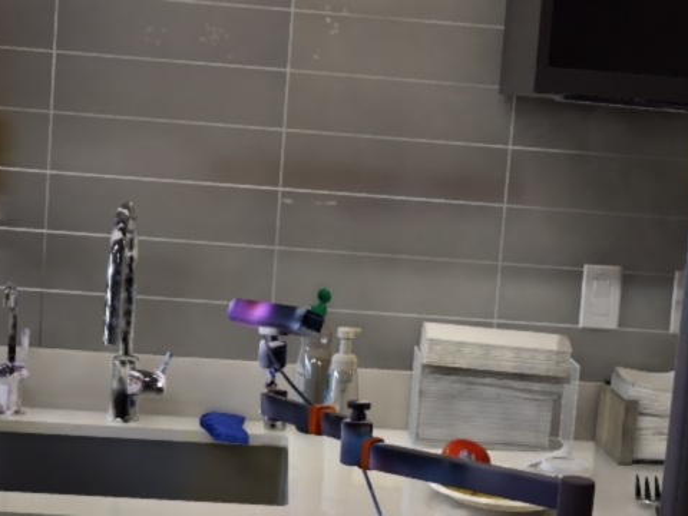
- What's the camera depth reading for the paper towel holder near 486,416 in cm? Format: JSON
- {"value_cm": 228}
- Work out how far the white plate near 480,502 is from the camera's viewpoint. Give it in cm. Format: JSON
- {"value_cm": 189}
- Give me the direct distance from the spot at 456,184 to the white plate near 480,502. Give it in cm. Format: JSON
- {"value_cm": 66}
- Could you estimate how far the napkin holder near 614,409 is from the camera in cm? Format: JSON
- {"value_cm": 228}
